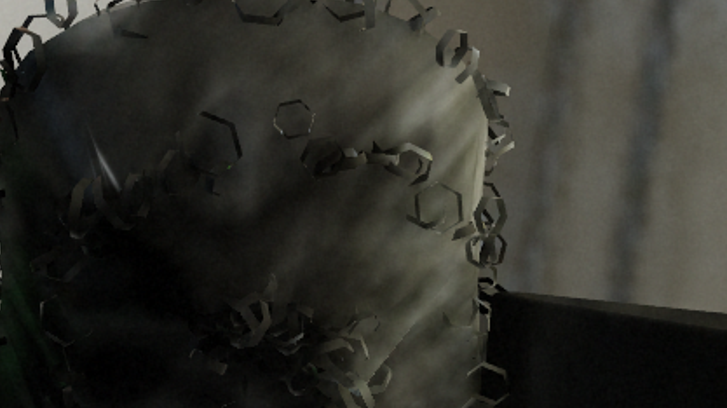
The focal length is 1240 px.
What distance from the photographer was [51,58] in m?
0.07

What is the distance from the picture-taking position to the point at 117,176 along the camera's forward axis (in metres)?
0.07

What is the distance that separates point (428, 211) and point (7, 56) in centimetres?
2.6

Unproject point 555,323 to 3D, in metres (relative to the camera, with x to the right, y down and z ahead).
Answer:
(0.012, 0.008, 0.082)

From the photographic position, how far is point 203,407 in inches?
3.17

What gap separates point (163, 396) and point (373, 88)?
0.079ft

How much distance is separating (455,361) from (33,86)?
0.04 meters

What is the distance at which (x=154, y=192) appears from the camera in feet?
0.22

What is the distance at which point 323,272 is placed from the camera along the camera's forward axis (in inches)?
2.91

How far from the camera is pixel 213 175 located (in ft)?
0.21

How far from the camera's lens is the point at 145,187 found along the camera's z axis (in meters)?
0.07

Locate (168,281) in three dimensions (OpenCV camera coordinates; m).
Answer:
(-0.011, 0.004, 0.070)

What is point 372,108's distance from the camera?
7.2 centimetres

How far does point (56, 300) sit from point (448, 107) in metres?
0.03

